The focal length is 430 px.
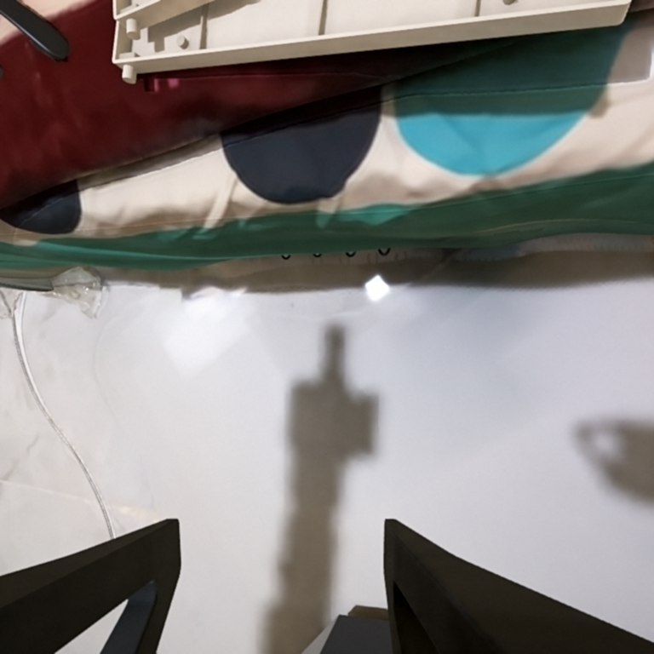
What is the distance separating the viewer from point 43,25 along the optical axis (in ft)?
0.828

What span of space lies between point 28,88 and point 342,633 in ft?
2.035

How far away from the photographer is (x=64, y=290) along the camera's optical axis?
2.412 ft

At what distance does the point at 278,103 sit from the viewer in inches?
9.07

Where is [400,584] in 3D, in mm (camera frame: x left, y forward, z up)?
(-14, 82, -49)

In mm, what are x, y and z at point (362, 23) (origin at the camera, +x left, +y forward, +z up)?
(-16, 191, 136)

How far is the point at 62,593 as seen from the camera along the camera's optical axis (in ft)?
0.198

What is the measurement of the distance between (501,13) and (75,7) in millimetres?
244

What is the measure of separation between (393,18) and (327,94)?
1.93 inches

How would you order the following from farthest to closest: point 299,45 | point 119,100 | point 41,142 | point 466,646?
1. point 41,142
2. point 119,100
3. point 299,45
4. point 466,646

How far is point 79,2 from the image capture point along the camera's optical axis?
9.95 inches

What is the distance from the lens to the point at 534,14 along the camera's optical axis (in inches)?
6.20

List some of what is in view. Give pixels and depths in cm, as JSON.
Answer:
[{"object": "black curved handle", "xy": [41, 38], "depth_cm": 25.2}]

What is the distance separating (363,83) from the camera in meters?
0.217

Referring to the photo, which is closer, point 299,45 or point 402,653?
point 402,653

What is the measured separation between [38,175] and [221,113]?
14.7 cm

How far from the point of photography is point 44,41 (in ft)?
0.828

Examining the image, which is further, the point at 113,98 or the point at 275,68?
the point at 113,98
